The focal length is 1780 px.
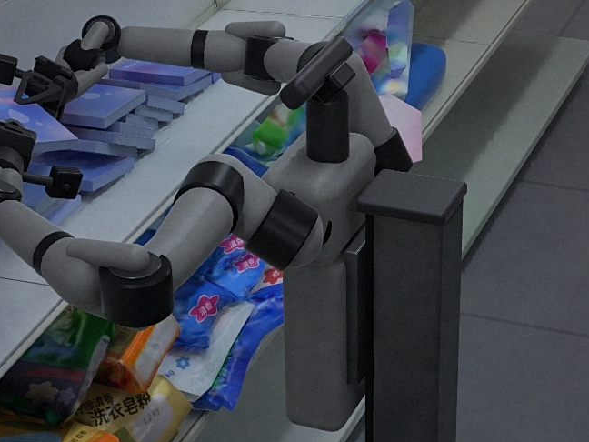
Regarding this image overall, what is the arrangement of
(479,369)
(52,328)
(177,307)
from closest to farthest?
(52,328)
(177,307)
(479,369)

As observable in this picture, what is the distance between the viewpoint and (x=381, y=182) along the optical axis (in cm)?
248.2

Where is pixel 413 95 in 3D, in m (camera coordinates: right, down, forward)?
(0.287, -0.305, 4.319)

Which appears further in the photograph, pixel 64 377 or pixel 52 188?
pixel 64 377

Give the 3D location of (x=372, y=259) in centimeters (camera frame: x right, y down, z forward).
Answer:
(10.8, 5.4, 248.2)

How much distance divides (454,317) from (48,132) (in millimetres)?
657

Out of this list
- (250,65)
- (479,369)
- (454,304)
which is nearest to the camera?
(454,304)

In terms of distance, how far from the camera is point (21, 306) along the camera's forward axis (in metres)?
2.587

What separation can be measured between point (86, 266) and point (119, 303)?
67 mm

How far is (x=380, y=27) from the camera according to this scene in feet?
14.633

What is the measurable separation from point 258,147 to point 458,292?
1236 millimetres

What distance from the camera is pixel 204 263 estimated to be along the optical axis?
3.310m

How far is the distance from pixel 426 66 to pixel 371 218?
6.714 ft

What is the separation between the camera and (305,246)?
7.709 ft

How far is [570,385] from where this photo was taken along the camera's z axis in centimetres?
425.9

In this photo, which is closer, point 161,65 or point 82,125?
point 82,125

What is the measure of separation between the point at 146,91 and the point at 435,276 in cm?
82.3

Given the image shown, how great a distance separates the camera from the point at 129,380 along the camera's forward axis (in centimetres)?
299.4

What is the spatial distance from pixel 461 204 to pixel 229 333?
3.061 feet

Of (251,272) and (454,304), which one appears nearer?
(454,304)

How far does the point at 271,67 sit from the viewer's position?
2768mm

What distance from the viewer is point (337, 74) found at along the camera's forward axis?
2.407 meters

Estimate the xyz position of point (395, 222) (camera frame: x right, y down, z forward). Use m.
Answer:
(0.138, 0.002, 2.430)
